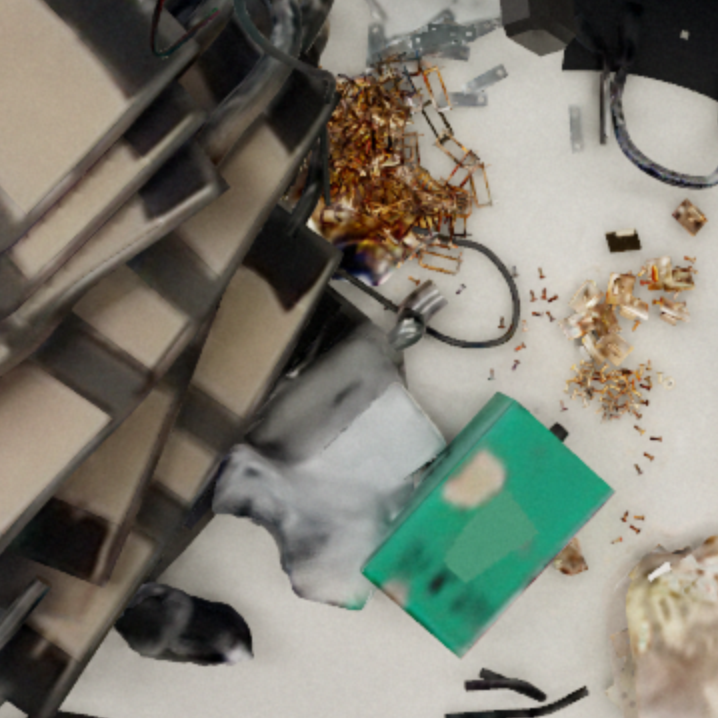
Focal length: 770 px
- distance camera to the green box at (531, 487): 50.3 cm
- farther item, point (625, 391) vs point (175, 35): Point (625, 391)
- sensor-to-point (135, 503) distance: 51.8 cm
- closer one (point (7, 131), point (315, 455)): Point (7, 131)
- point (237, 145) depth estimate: 49.5 cm
